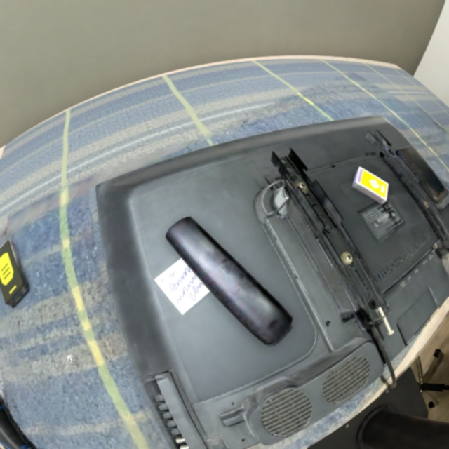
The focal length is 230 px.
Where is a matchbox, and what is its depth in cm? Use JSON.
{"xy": [379, 186], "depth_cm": 27.0}
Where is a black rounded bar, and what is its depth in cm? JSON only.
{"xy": [234, 278], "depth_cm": 23.6}
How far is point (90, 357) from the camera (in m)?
0.24
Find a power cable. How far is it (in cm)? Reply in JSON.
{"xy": [385, 356], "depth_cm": 19.3}
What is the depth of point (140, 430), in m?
0.20
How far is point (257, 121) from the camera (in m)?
0.47
